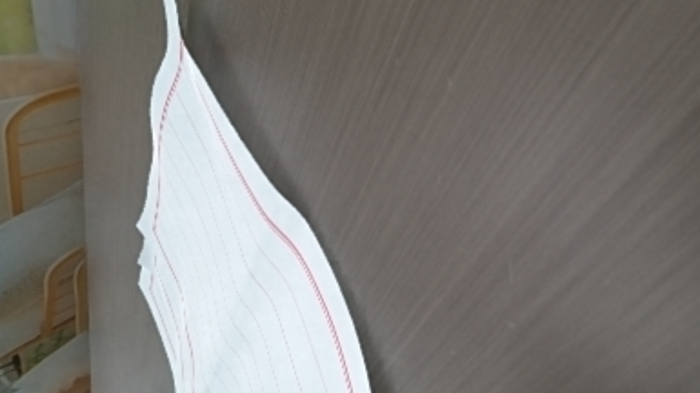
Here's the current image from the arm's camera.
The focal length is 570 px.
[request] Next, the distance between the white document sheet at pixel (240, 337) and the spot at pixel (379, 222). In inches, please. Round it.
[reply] approx. 5 in
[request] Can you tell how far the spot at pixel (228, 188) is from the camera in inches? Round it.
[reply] approx. 9 in
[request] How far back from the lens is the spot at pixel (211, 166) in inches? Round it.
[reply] approx. 10 in
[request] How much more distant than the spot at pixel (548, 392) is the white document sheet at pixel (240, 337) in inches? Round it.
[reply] approx. 5 in
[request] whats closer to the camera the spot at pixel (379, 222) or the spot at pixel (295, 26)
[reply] the spot at pixel (379, 222)
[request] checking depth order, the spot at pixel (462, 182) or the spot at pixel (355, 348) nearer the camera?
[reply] the spot at pixel (462, 182)
